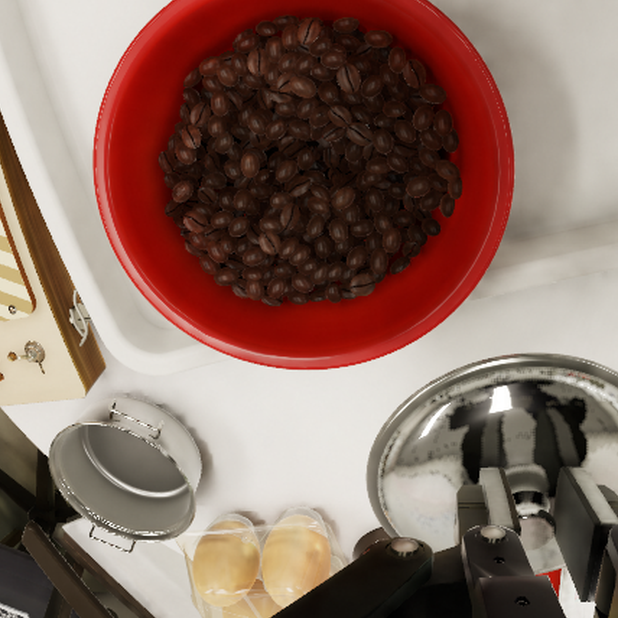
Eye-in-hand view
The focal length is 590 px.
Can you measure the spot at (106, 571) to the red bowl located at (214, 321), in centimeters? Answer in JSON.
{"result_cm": 90.0}
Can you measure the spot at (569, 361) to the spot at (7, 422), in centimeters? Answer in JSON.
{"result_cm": 158.3}
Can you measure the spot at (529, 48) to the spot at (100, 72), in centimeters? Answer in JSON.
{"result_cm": 19.8}
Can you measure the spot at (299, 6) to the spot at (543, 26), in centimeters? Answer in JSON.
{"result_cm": 10.5}
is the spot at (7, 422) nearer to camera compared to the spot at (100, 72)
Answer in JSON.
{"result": false}
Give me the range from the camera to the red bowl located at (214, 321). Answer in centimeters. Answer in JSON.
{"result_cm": 25.2}
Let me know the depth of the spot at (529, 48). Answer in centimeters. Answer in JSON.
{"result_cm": 22.5}
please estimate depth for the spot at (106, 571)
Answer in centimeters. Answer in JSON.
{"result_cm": 95.0}
